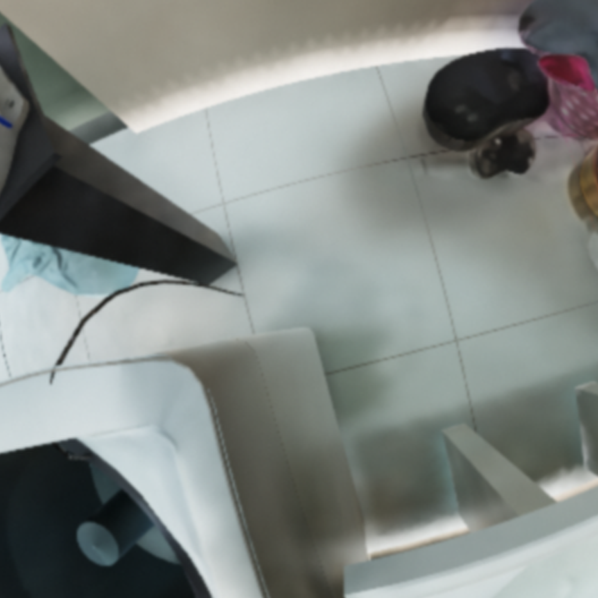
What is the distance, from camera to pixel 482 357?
1.195 m

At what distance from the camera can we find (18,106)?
317 millimetres

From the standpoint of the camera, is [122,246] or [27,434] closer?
[27,434]

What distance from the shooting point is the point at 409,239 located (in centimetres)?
123.7

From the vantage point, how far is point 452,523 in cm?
117.2

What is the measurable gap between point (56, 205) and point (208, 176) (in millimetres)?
883

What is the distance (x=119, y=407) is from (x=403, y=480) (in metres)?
1.112

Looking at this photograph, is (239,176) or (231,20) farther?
(239,176)

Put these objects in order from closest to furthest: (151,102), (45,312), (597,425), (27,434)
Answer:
(27,434)
(597,425)
(151,102)
(45,312)

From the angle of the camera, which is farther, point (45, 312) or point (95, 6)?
point (45, 312)

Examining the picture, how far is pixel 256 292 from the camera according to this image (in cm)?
127.6

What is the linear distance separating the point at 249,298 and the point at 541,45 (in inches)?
41.54

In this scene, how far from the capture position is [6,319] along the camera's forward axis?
1.378 metres

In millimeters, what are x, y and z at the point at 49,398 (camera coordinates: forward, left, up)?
(321, 219, -80)

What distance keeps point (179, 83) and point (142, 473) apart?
1.162m

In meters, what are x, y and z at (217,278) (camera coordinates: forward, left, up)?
(1.284, 0.248, 0.064)

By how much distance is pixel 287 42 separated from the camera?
107.6 centimetres

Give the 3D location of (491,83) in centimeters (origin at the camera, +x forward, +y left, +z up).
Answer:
(92.6, -47.4, 57.1)

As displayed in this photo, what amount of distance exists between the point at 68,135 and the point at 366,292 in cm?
92.3

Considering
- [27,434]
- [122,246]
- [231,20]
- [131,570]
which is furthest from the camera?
[231,20]

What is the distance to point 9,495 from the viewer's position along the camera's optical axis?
23.11 inches

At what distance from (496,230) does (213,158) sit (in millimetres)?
920

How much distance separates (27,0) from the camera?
2.058 feet
